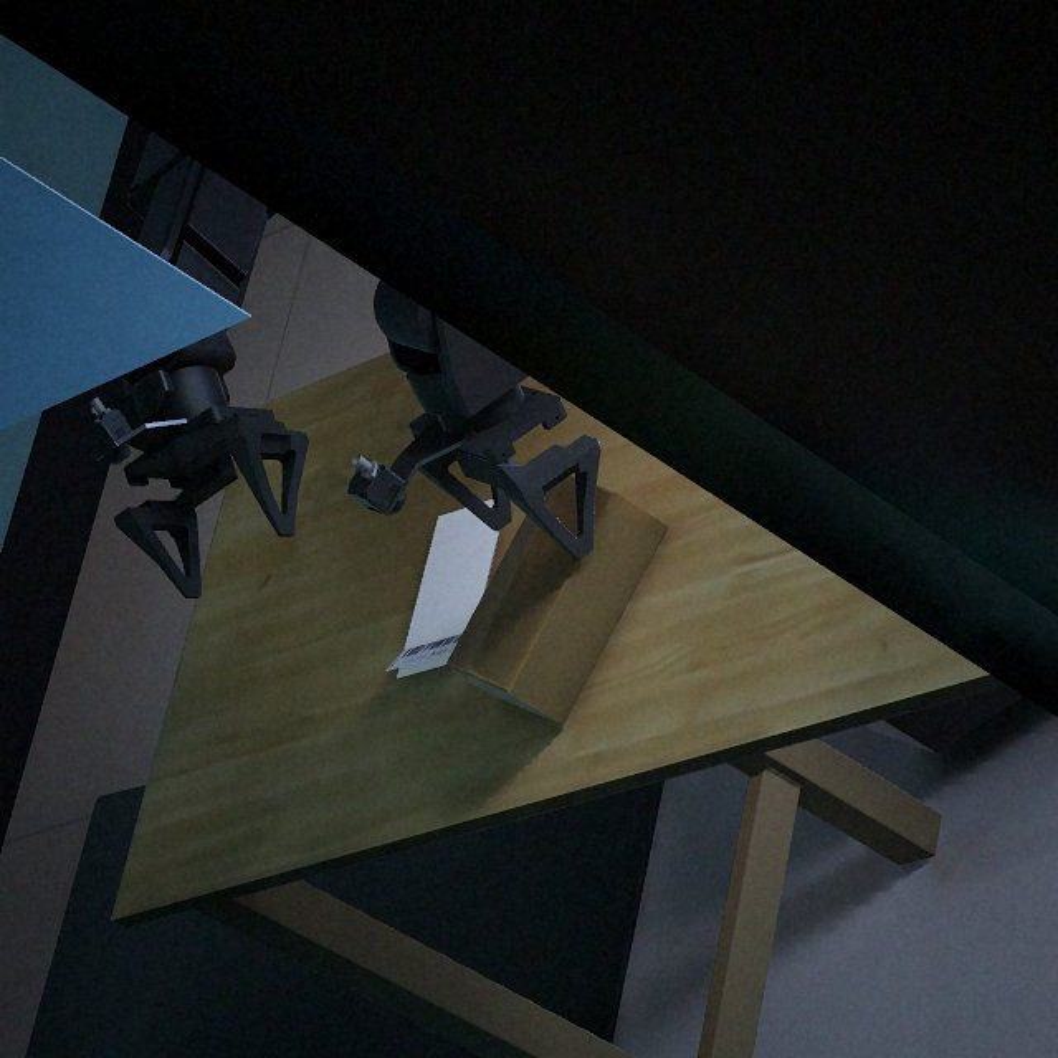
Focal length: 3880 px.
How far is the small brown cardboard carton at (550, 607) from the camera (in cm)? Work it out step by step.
True span: about 15.3 cm
Edges: (502, 699), (613, 492)
Span in pixels = sqrt((613 - 502)^2 + (699 - 492)^2) = 235 px
Depth = focal length * true span / span in pixels = 3880 * 15.3 / 235 = 252.6 cm
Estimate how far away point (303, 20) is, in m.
1.544
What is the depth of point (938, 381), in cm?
168.9
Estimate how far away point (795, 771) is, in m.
3.287
